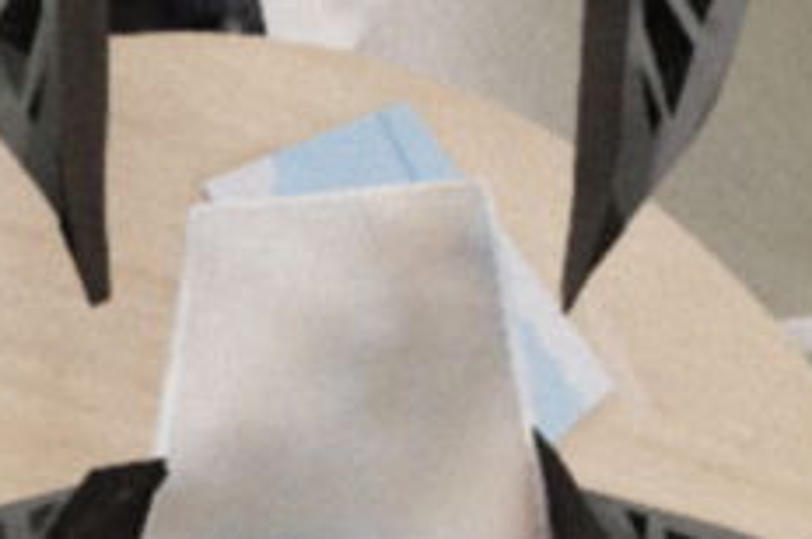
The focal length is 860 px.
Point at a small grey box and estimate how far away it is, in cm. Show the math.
Pixel: (379, 488)
Endpoints: (157, 421), (531, 387)
Apparent size = √((531 - 157)² + (421 - 387)²) = 376 px
Real size ≈ 5.1 cm
Distance = focal length × real size / apparent size = 860 × 5.1 / 376 = 11.7 cm
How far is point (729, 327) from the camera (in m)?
0.726
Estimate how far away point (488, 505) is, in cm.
10.5
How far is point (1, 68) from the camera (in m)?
0.130
